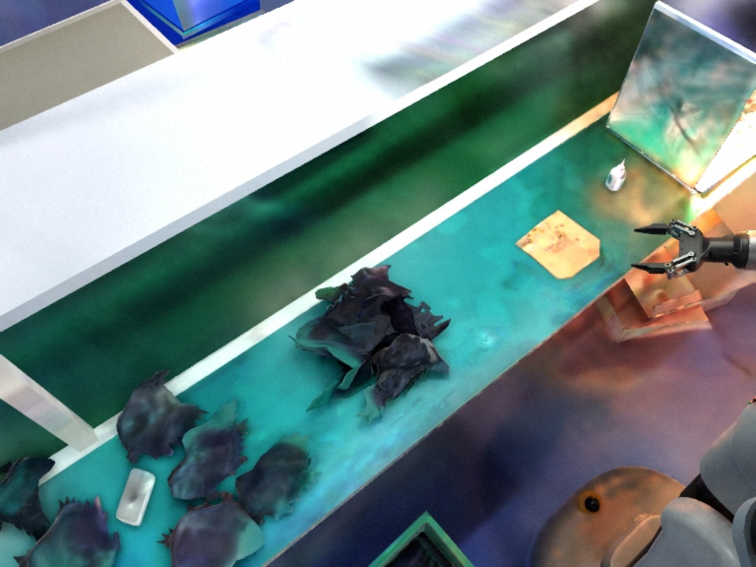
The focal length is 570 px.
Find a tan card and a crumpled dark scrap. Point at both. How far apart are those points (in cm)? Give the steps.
Tan card: at (566, 248), depth ≈ 142.4 cm
Crumpled dark scrap: at (395, 365), depth ≈ 121.3 cm
Gap in the image plane ≈ 50.5 cm
Depth gap = 142.4 − 121.3 = 21.1 cm
Straight-line distance = √(gap in the image plane² + depth gap²) = √(50.5² + 21.1²) = 54.7 cm
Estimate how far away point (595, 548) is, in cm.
150.9
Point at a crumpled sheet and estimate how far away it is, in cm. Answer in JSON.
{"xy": [337, 347], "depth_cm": 121.3}
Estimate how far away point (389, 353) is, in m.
1.216
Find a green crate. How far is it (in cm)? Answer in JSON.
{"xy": [452, 553], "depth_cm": 128.4}
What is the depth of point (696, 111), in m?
1.392
